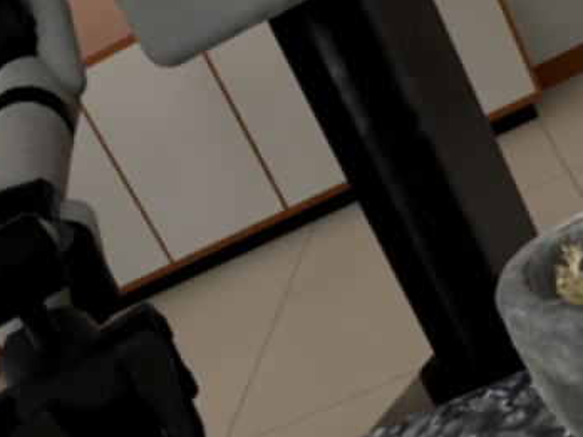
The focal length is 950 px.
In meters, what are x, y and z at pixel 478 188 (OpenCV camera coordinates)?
(0.168, -0.027, 0.851)

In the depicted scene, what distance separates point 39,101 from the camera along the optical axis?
2.381 ft

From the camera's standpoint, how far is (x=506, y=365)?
0.860 m

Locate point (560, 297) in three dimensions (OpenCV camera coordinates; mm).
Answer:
(79, 23, 274)

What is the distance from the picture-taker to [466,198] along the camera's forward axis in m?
0.834

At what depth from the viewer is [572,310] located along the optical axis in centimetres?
23.2

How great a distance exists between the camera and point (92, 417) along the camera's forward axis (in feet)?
1.595

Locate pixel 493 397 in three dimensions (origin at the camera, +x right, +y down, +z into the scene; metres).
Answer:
(0.091, 0.081, 0.420)

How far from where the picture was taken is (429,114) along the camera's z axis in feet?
2.696

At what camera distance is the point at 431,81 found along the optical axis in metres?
0.834

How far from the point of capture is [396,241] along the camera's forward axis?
0.876m

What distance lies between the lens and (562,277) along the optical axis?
0.915 feet
